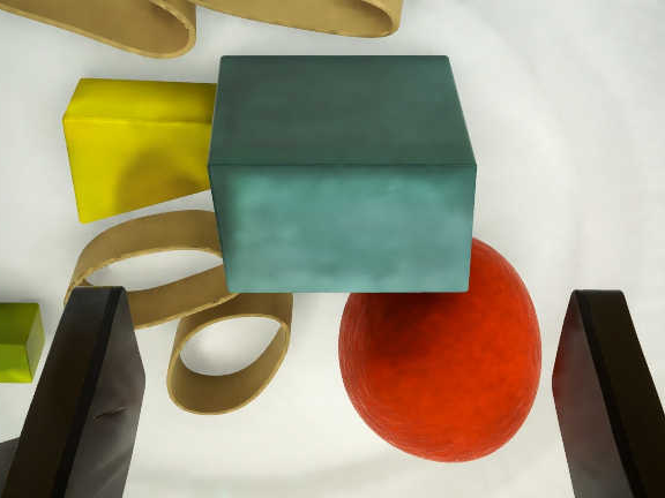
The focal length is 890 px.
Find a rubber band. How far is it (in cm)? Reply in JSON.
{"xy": [141, 238], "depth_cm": 18.1}
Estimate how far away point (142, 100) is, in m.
0.16
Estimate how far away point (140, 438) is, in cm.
23.9
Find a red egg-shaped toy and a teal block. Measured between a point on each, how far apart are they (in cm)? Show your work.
Red egg-shaped toy: pixel (443, 344), depth ≈ 15.5 cm
Teal block: pixel (382, 161), depth ≈ 13.7 cm
Gap across the image ≈ 3.2 cm
Depth gap = 15.5 − 13.7 = 1.8 cm
Distance = √(gap across the image² + depth gap²) = √(3.2² + 1.8²) = 3.7 cm
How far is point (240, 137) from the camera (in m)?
0.14
